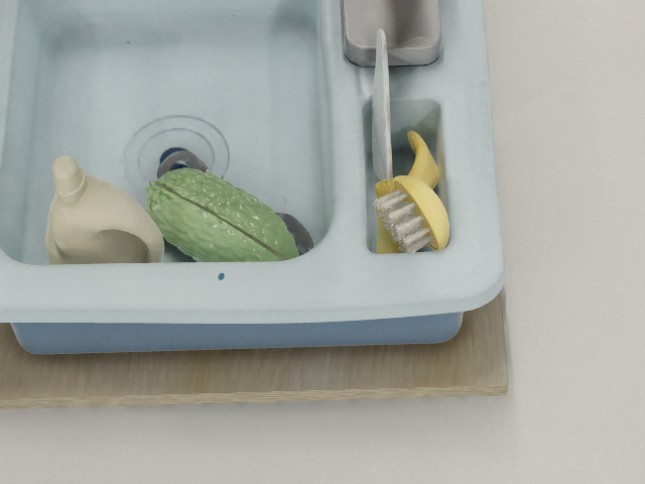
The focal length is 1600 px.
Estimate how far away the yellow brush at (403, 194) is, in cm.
78.6
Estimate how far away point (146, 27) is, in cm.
93.4
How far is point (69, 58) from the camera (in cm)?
92.7
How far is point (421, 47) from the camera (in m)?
0.826
